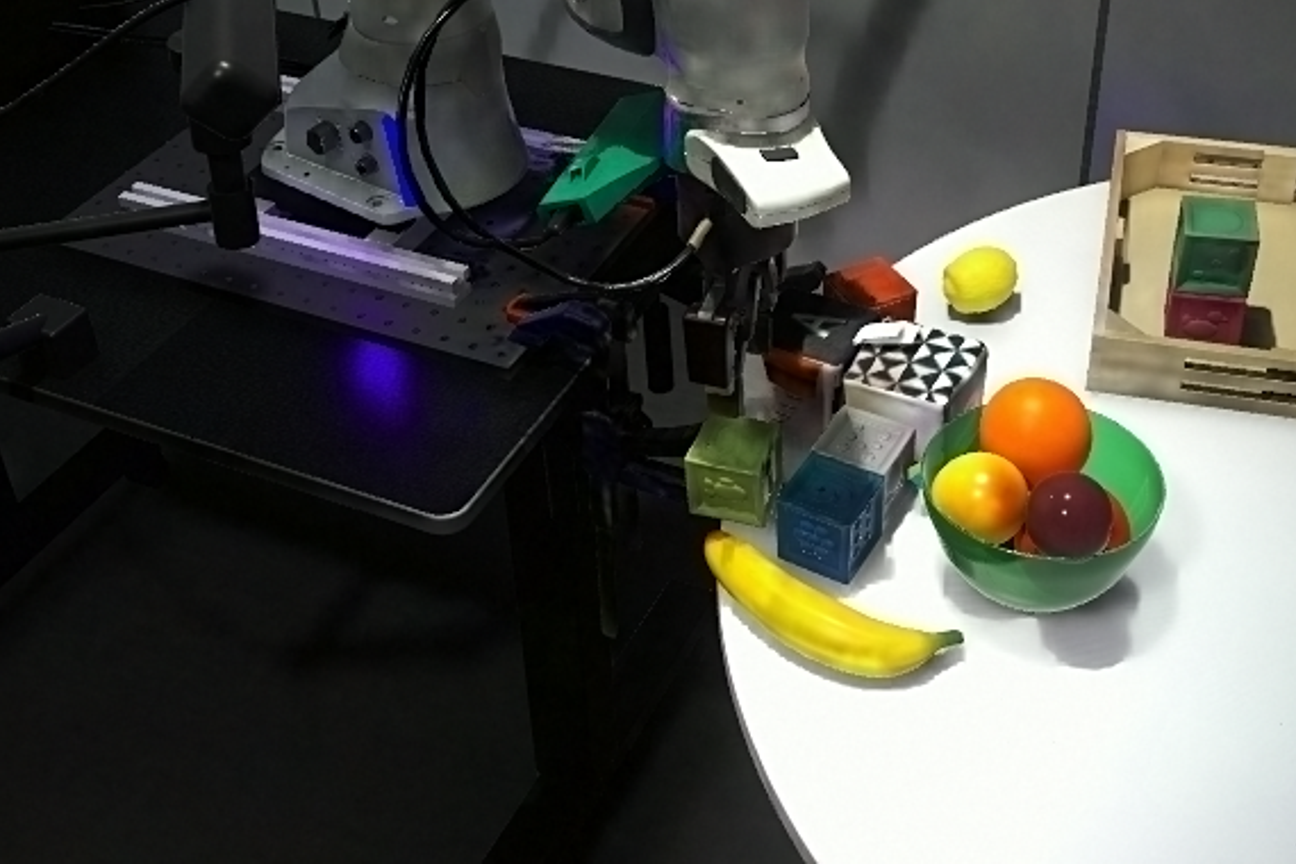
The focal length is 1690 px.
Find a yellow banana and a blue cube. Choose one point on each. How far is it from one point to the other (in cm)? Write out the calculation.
Yellow banana: at (831, 624), depth ≈ 104.2 cm
Blue cube: at (821, 514), depth ≈ 109.2 cm
Difference in the image plane ≈ 6.1 cm
Depth difference = 109.2 − 104.2 = 5.0 cm
Total distance = √(difference in the image plane² + depth difference²) = √(6.1² + 5.0²) = 7.9 cm
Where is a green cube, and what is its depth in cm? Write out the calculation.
Pixel: (721, 458)
Opposite edges: (724, 520), (745, 416)
Apparent size = √((745 − 724)² + (520 − 416)²) = 106 px
True size ≈ 7.3 cm
Depth = focal length × true size ÷ apparent size = 1690 × 7.3 ÷ 106 = 116.4 cm
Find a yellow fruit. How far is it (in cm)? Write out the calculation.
Pixel: (985, 267)
Opposite edges: (943, 291), (1016, 267)
Apparent size = √((1016 − 943)² + (291 − 267)²) = 77 px
True size ≈ 5.9 cm
Depth = focal length × true size ÷ apparent size = 1690 × 5.9 ÷ 77 = 129.5 cm
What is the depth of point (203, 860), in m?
1.837
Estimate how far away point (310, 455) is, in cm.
119.4
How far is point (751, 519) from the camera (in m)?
1.161
